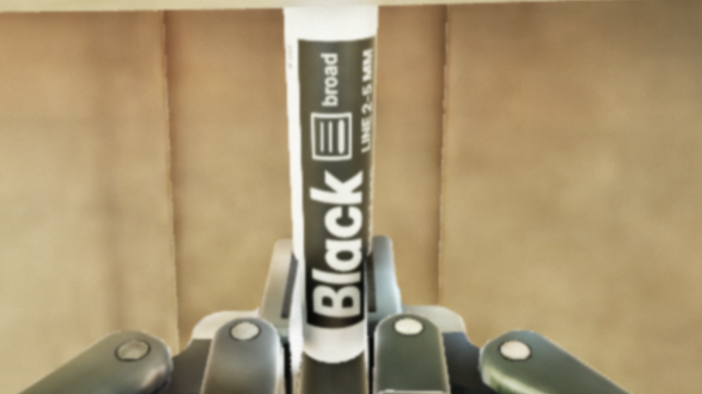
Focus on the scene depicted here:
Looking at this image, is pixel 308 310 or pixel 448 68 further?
pixel 448 68

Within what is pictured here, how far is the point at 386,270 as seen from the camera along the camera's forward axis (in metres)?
0.15

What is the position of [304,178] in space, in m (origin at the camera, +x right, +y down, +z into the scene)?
(-0.009, -0.004, 0.144)

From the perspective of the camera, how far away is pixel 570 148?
219 millimetres

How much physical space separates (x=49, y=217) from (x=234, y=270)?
0.06 m

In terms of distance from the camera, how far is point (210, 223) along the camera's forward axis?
22.9 cm

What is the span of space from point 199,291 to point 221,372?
0.12 meters

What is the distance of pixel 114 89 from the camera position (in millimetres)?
216

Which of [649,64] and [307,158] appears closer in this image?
[307,158]

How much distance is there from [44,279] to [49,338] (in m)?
0.02

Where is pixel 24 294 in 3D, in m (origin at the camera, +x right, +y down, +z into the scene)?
(-0.106, 0.032, 0.230)

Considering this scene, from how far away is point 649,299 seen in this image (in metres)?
0.23

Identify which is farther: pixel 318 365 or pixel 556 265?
pixel 556 265

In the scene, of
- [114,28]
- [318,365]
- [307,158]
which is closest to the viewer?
[307,158]

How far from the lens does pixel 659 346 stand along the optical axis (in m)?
0.23

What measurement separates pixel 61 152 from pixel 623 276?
183 millimetres

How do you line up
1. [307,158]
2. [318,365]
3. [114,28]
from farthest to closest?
[114,28] → [318,365] → [307,158]

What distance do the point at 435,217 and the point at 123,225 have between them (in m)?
0.10

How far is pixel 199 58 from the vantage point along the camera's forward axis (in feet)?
0.72

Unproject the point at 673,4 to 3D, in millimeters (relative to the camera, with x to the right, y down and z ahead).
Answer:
(96, -57, 209)

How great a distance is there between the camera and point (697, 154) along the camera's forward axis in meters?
0.22

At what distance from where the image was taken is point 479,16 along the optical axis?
211 mm

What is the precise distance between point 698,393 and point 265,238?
0.15 metres
